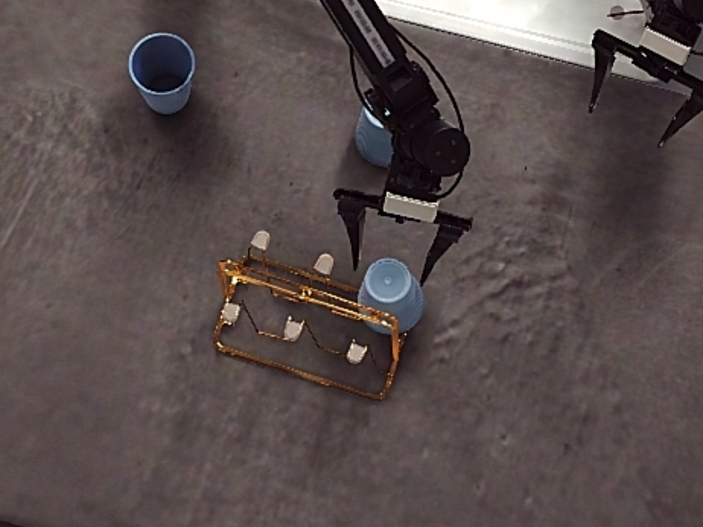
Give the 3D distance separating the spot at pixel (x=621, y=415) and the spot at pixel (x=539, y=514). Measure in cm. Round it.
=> Roughly 17 centimeters.
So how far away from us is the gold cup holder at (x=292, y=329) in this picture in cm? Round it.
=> Roughly 446 centimeters.
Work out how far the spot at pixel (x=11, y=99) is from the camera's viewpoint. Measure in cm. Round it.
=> Roughly 471 centimeters.
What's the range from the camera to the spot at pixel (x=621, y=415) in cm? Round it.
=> Roughly 457 centimeters.
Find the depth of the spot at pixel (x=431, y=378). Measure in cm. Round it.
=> Roughly 459 centimeters.
